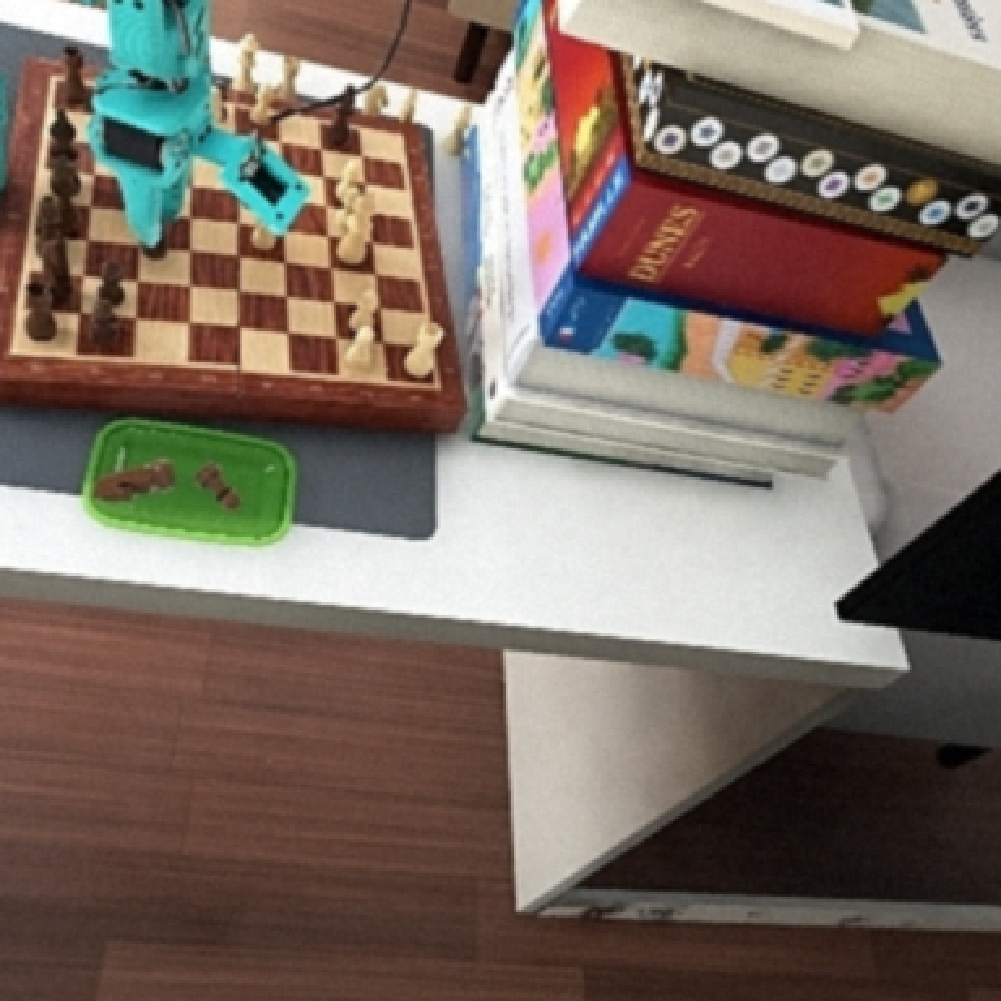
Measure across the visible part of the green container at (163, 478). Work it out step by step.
Actual span: about 11.3 cm
Edge pixels: (88, 468), (293, 497)
Span in the image = sqrt((293 - 88)^2 + (497 - 468)^2) = 207 px
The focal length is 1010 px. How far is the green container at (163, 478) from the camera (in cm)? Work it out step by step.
Depth = focal length * actual span / span in the image = 1010 * 11.3 / 207 = 55.1 cm
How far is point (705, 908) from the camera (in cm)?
123.1
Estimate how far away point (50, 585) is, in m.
0.538
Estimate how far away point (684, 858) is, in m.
1.333
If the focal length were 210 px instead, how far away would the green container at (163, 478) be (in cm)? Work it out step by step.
Depth = focal length * actual span / span in the image = 210 * 11.3 / 207 = 11.5 cm
